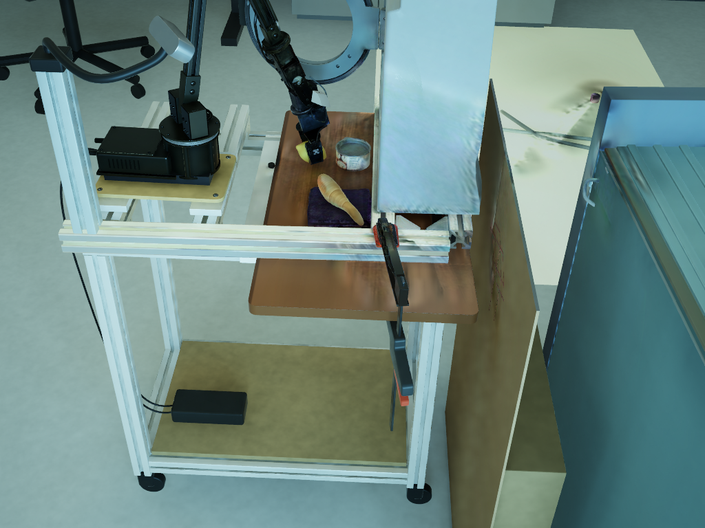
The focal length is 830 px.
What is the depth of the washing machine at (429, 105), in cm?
124.9
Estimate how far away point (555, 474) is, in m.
1.207
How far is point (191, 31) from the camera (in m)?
1.270
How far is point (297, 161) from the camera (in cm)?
156.5
